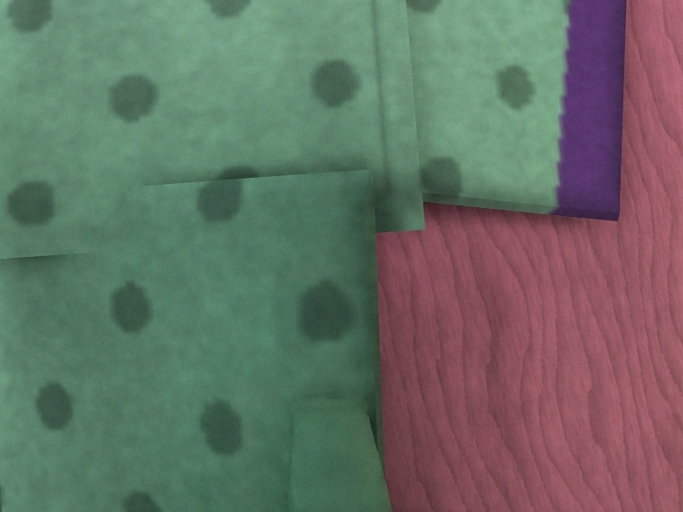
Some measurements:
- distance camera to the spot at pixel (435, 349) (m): 0.160
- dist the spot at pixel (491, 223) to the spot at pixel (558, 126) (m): 0.027
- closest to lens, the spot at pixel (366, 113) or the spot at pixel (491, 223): spot at pixel (366, 113)
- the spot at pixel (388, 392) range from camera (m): 0.159
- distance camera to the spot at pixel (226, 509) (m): 0.113
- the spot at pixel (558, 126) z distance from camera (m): 0.143
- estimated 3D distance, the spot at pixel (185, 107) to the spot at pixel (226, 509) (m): 0.068
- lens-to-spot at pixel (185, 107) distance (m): 0.128
